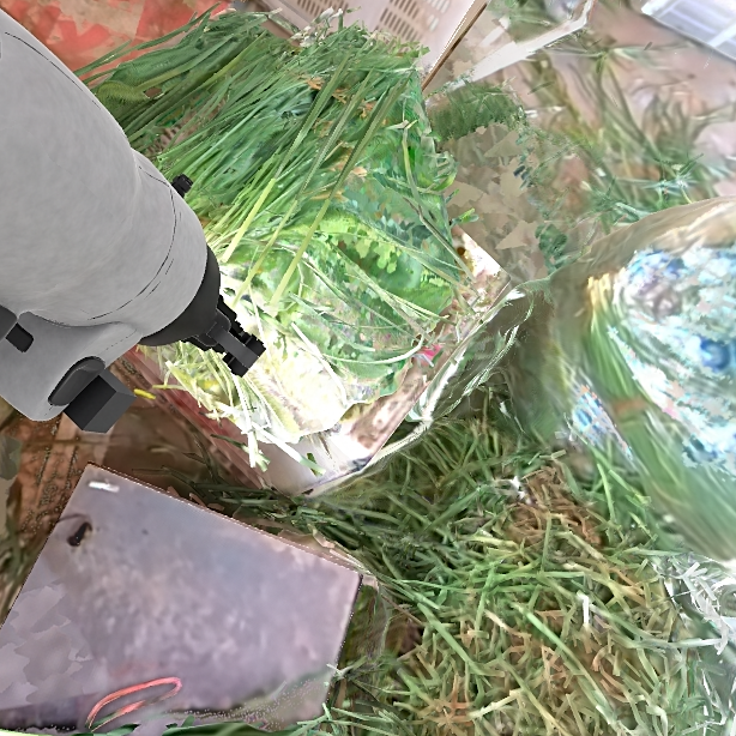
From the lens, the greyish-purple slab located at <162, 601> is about 726 millimeters away.
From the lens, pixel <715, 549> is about 1012 millimeters away.
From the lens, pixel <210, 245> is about 602 millimeters away.
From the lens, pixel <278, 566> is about 783 millimeters away.
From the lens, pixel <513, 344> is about 1120 millimeters away.
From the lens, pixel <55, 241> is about 206 millimeters away.
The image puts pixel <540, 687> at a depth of 905 millimeters.
